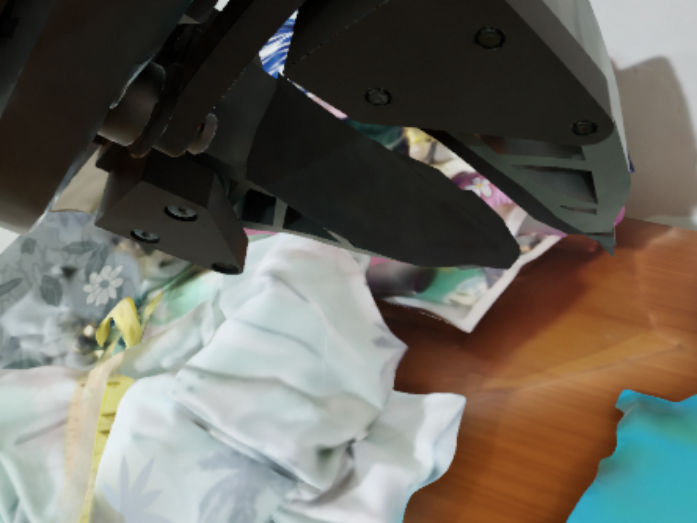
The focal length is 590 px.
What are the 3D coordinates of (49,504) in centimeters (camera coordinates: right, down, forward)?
(-10.4, 8.0, 17.0)

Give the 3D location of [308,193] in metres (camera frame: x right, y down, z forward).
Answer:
(-0.008, -0.013, 0.110)

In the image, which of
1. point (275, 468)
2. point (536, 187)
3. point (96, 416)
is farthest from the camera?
point (96, 416)

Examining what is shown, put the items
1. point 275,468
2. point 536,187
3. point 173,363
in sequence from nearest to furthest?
point 536,187
point 275,468
point 173,363

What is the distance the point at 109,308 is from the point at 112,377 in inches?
2.61

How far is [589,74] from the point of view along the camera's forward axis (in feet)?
0.193

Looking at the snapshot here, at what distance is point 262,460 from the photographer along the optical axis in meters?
0.181

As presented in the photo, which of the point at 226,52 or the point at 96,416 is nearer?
the point at 226,52

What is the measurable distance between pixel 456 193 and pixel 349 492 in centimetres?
10.0

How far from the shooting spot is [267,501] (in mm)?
171

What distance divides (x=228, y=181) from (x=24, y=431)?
15.9 centimetres

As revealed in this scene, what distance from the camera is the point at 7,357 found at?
247 mm

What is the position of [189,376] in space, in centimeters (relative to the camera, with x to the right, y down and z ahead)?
(-5.4, 3.8, 19.0)

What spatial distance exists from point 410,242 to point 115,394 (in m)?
0.147

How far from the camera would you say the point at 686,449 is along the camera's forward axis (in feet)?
0.552

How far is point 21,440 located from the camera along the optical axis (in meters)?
0.194

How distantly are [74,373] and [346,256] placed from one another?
126 millimetres

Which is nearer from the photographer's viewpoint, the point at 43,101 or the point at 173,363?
the point at 43,101

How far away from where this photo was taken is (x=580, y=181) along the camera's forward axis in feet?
0.318

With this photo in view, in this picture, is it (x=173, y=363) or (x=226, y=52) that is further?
(x=173, y=363)

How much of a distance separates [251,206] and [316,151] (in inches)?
0.74

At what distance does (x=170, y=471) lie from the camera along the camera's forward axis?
0.173 meters

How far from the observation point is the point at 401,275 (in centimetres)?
30.5
